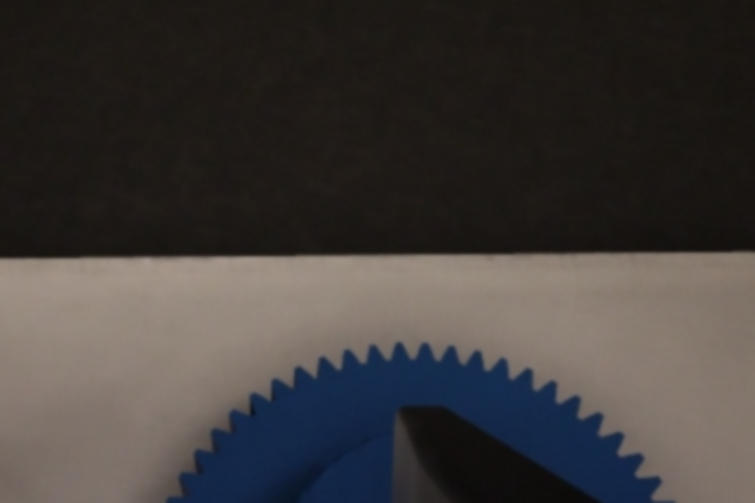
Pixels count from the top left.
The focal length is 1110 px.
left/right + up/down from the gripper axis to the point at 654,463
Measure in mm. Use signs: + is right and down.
[60, 21]

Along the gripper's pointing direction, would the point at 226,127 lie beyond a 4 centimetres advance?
Yes

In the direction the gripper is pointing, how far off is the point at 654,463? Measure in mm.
38

